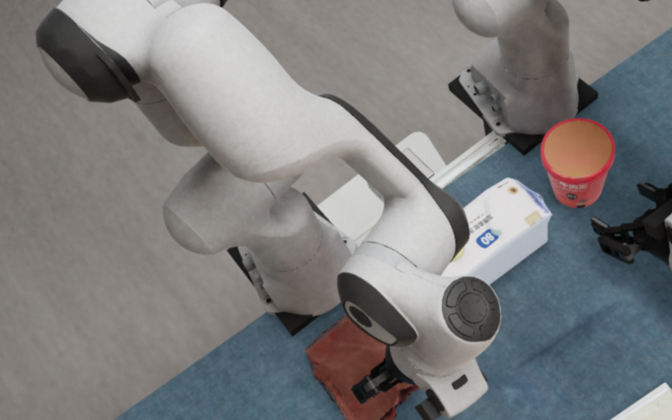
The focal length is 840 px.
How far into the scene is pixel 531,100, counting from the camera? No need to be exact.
1.4 metres.
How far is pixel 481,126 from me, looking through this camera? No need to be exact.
2.4 metres.
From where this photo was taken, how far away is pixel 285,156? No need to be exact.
0.8 metres.
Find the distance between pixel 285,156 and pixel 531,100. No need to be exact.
0.7 metres.
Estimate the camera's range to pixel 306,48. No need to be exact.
2.7 metres.
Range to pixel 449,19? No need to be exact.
2.6 metres.
